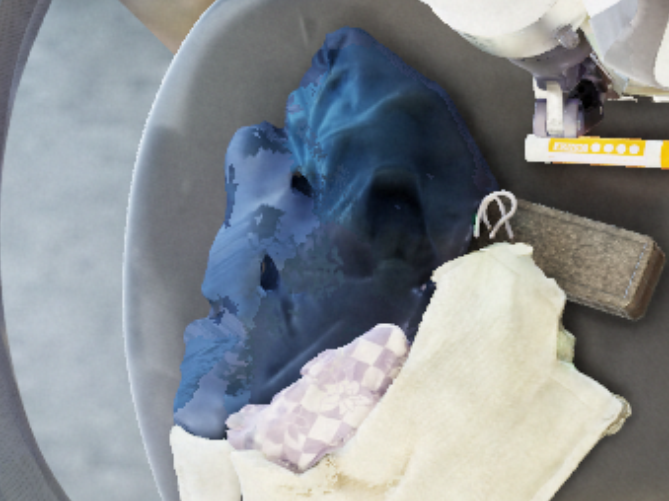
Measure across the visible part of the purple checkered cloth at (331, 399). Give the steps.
Real span ≈ 11.4 cm
Opposite edges: (257, 451), (411, 345)
Span in pixels = √((411 − 257)² + (451 − 345)²) = 187 px
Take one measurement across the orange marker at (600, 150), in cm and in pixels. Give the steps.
Real span ≈ 9.2 cm
Opposite edges: (525, 147), (659, 154)
Span in pixels = √((659 − 525)² + (154 − 147)²) = 134 px
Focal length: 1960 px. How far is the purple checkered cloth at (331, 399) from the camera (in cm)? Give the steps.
Depth = focal length × real span ÷ span in pixels = 1960 × 11.4 ÷ 187 = 119.5 cm
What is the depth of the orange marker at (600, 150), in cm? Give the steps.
Depth = focal length × real span ÷ span in pixels = 1960 × 9.2 ÷ 134 = 134.6 cm
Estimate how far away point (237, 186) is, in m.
1.29
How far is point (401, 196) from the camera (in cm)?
127.7
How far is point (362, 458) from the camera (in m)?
1.18
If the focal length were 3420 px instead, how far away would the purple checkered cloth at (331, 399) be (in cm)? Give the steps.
Depth = focal length × real span ÷ span in pixels = 3420 × 11.4 ÷ 187 = 208.5 cm
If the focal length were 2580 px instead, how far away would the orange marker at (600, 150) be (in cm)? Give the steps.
Depth = focal length × real span ÷ span in pixels = 2580 × 9.2 ÷ 134 = 177.1 cm
